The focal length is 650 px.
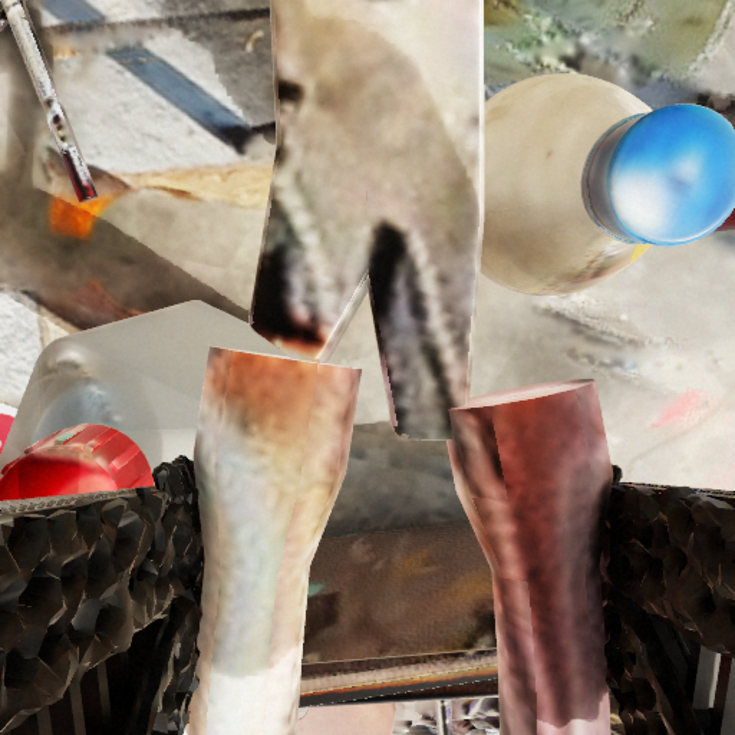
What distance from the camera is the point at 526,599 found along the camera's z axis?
7.6cm

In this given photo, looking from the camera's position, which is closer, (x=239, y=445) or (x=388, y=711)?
(x=239, y=445)

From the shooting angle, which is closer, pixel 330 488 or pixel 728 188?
pixel 330 488

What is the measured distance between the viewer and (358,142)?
0.079 m

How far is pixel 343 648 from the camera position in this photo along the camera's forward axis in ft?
1.009

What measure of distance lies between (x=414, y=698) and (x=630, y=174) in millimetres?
245

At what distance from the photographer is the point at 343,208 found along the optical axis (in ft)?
0.258

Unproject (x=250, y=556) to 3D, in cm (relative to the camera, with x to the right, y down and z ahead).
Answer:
(-1.3, 2.2, 7.5)

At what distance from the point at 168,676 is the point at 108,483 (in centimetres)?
11.7

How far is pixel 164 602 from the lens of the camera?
0.065 metres

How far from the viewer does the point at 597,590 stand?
7.8 centimetres

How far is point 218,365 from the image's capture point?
7.5cm

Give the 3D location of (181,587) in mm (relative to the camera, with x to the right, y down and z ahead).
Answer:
(-20, 24, 71)

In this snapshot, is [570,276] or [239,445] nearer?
[239,445]

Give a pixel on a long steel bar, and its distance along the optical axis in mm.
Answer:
(49, 89), 355 mm

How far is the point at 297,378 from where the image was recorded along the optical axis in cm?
7.3

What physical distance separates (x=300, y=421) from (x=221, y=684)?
0.033m

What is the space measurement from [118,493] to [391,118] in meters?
0.053
